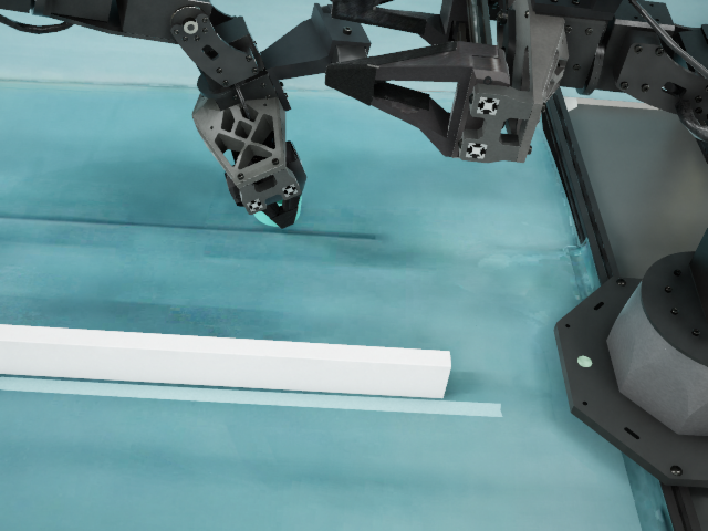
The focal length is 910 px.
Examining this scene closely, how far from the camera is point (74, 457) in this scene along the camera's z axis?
654mm

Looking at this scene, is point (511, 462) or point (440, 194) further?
point (440, 194)

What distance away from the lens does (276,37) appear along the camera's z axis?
982mm

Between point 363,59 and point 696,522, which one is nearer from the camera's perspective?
point 363,59

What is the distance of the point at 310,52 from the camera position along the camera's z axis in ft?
2.31

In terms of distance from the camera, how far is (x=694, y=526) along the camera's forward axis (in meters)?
0.64

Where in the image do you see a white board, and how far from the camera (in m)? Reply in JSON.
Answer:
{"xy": [326, 368], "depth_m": 0.695}

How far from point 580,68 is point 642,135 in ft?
1.76

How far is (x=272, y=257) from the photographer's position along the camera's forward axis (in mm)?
821

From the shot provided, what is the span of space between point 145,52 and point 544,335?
519 mm

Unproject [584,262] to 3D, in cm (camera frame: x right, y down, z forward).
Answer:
(21.5, -0.3, 84.8)

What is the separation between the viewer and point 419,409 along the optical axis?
28.05 inches

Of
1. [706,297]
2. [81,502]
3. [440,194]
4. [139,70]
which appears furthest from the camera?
[139,70]

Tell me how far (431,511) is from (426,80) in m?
0.32

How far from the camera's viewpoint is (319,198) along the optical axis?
885 millimetres

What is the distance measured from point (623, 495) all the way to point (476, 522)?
0.385ft

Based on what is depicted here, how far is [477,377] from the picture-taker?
0.74 metres

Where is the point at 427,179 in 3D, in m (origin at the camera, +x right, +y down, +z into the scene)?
(0.074, -0.087, 0.922)
